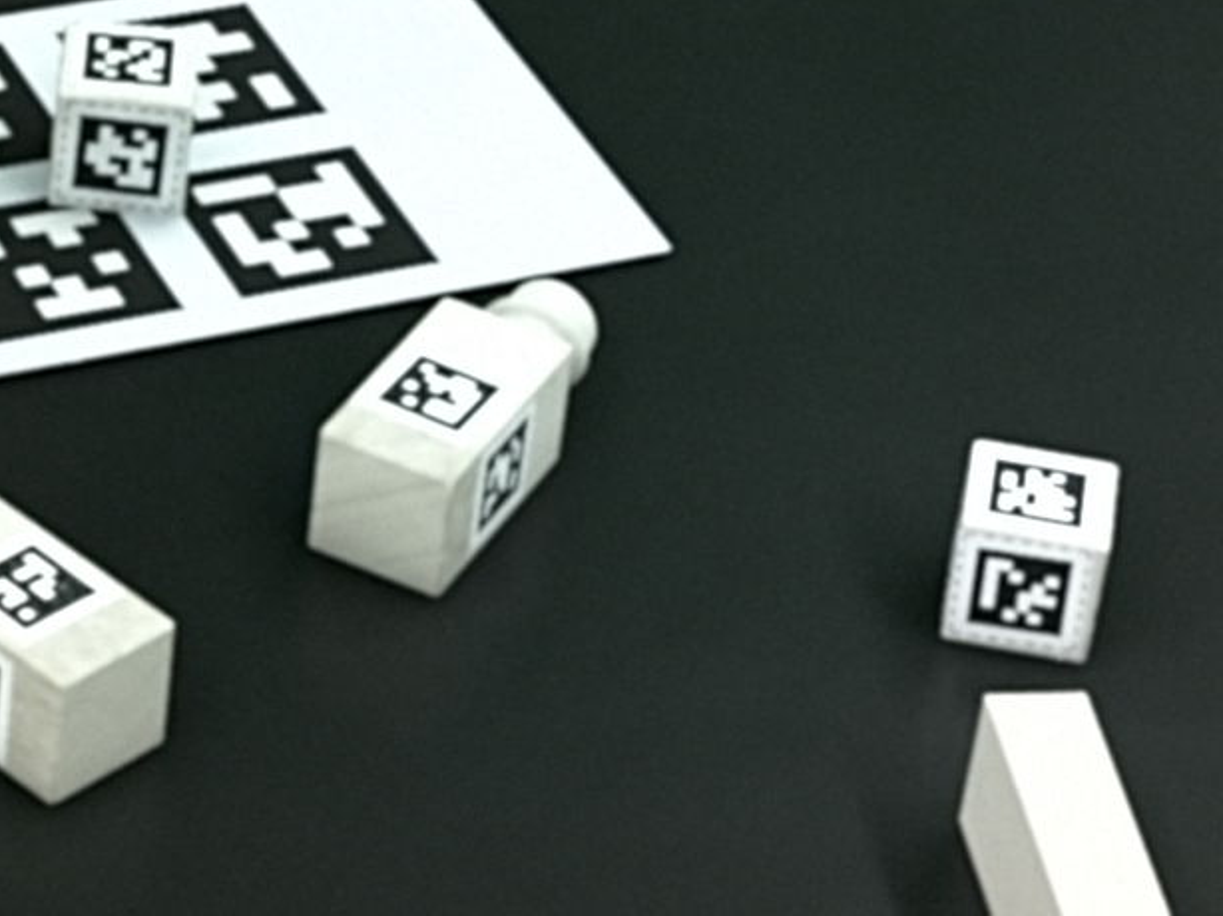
Quick check: the white marker cube at column 1038, row 570 wider than 5.4 centimeters?
Answer: No.
